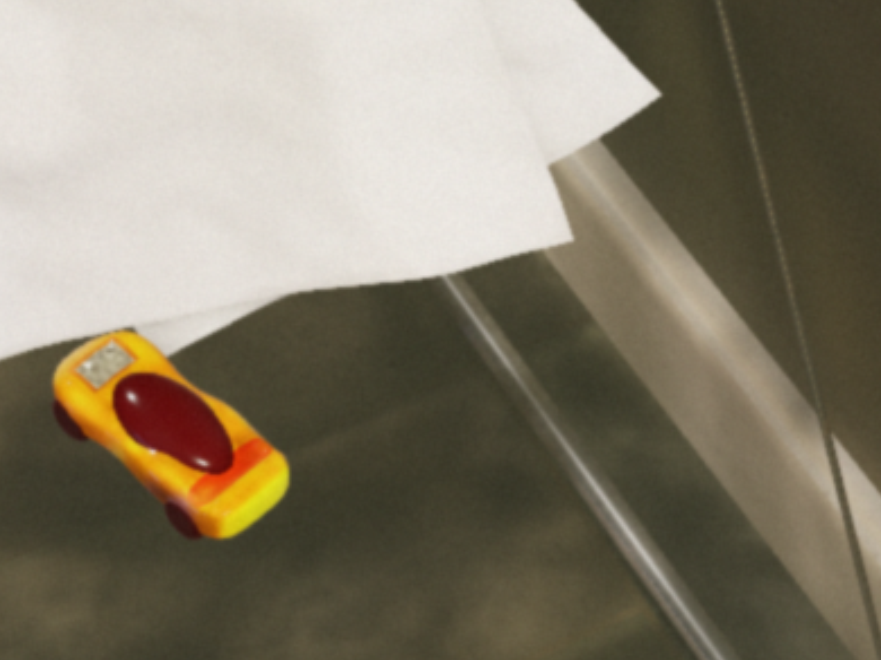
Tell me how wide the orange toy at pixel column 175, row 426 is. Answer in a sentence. It measures about 0.03 meters.
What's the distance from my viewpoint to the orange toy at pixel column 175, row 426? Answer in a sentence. That's 1.15 meters.
